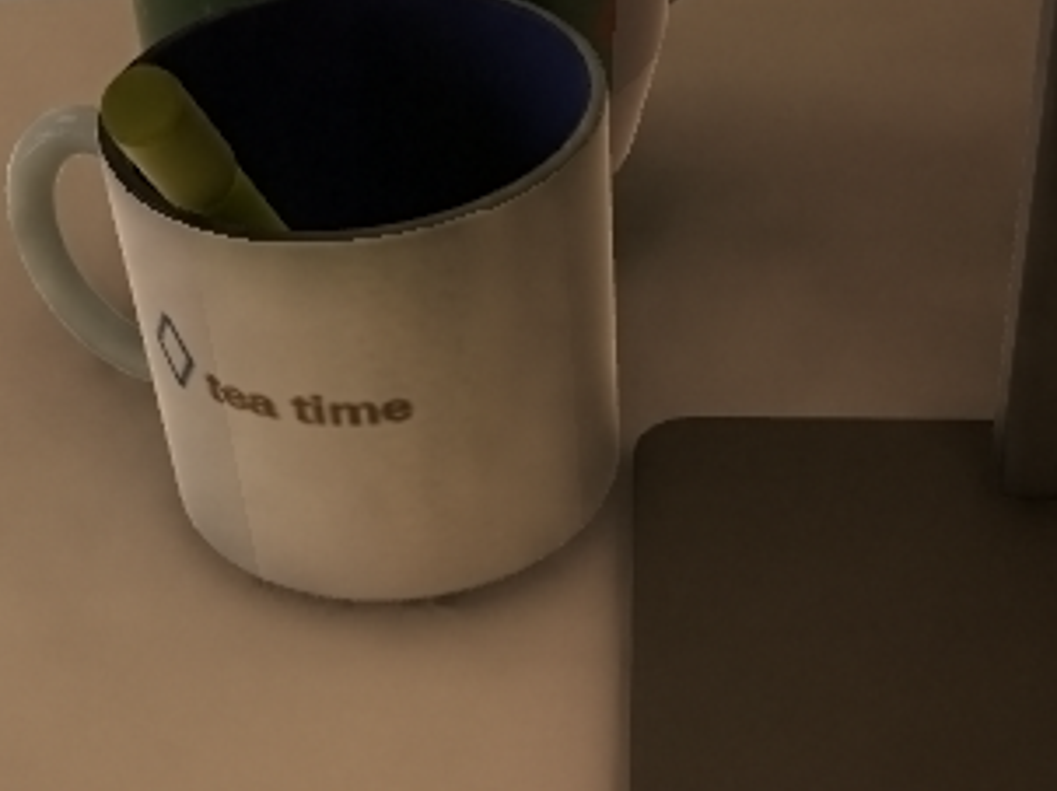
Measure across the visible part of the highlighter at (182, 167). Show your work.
Real span ~ 1.5 cm
Endpoints: (157, 187), (222, 136)
Span in pixels = sqrt((222 - 157)**2 + (187 - 136)**2) = 83 px
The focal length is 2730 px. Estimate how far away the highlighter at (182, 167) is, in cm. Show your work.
Depth = focal length * real span / span in pixels = 2730 * 1.5 / 83 = 49.3 cm
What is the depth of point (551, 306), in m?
0.535
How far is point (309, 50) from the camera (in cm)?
59.0
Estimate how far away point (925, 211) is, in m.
0.670
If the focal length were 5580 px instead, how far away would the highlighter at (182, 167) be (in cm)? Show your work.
Depth = focal length * real span / span in pixels = 5580 * 1.5 / 83 = 100.8 cm
